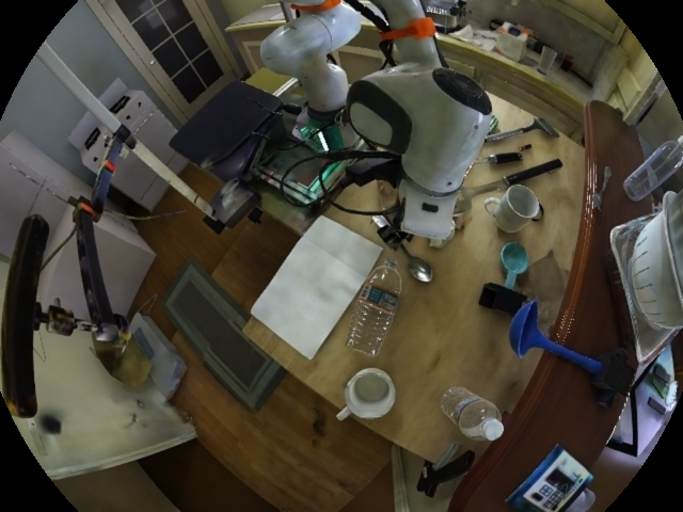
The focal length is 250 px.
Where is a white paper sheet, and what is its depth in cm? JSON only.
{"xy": [340, 270], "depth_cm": 53.6}
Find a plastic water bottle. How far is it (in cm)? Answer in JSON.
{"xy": [359, 337], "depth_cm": 43.6}
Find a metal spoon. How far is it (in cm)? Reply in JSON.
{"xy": [426, 273], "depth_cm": 50.2}
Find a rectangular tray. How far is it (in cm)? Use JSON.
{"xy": [618, 274], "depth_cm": 25.1}
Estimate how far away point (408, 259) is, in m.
0.52
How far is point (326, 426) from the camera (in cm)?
122.1
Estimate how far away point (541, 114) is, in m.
0.84
